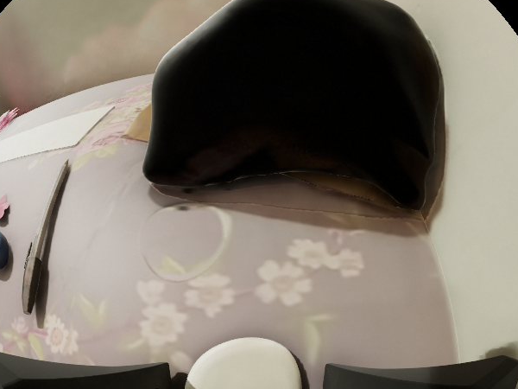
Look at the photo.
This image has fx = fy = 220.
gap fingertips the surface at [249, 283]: 2 inches
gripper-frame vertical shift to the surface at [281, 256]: 2 inches up
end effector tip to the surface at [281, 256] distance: 3 inches
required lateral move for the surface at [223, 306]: left
